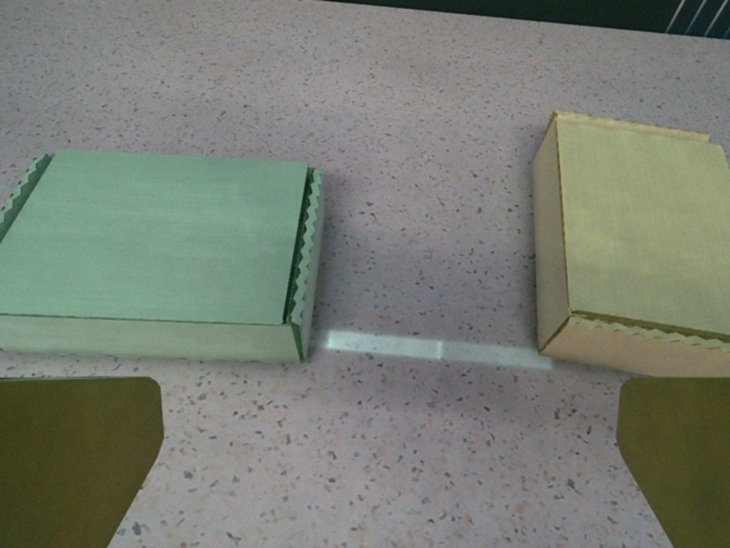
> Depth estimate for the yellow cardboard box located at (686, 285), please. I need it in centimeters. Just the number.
21.6
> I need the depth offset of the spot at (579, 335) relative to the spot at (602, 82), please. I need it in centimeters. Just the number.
-16.7
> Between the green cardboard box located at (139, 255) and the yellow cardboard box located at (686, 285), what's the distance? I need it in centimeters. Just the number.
26.4
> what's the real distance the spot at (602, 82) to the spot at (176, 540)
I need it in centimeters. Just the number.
43.0
